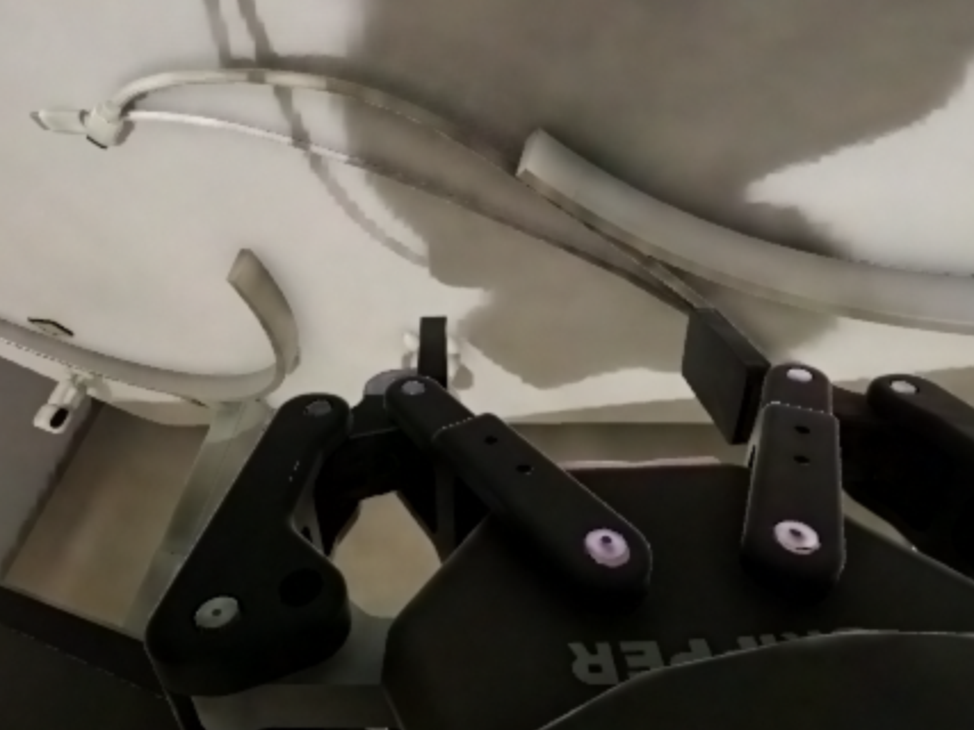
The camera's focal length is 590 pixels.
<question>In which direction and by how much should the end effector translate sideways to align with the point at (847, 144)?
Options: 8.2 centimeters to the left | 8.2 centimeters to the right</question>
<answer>8.2 centimeters to the right</answer>
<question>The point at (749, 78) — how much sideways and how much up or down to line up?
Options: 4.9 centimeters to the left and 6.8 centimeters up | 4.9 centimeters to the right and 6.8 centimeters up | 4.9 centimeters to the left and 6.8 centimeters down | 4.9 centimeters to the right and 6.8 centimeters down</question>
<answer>4.9 centimeters to the right and 6.8 centimeters up</answer>
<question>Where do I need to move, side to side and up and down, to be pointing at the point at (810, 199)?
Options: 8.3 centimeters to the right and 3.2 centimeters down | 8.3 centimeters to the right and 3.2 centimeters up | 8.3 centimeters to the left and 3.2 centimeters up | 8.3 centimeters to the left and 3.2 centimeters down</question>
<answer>8.3 centimeters to the right and 3.2 centimeters up</answer>
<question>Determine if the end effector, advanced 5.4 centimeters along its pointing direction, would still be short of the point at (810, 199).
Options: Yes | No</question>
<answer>No</answer>
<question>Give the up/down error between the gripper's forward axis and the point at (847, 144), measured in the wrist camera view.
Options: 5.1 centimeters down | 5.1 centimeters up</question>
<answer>5.1 centimeters up</answer>
